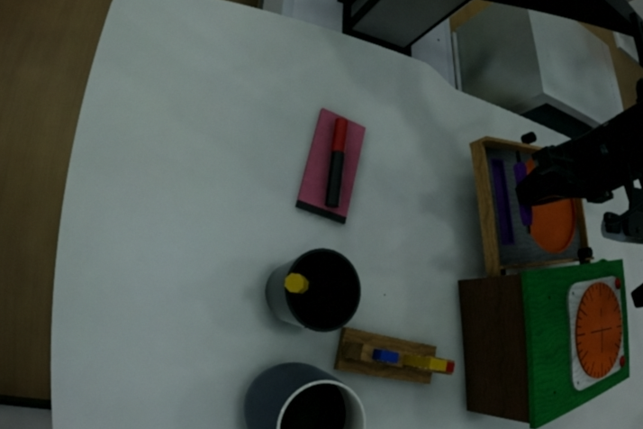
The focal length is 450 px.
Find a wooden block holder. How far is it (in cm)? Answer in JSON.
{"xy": [412, 357], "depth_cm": 41.0}
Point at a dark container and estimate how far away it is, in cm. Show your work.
Pixel: (338, 278)
Edges: (274, 314), (357, 273)
Apparent size = sqrt((357 - 274)^2 + (314 - 273)^2) = 93 px
Physical size: about 8.6 cm
Depth = focal length * physical size / apparent size = 450 * 8.6 / 93 = 41.6 cm
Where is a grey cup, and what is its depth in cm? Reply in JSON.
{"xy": [317, 427], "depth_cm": 36.9}
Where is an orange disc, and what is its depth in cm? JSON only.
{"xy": [590, 338], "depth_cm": 46.7}
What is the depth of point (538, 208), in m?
0.56
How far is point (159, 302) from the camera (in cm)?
36.5
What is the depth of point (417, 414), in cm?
47.5
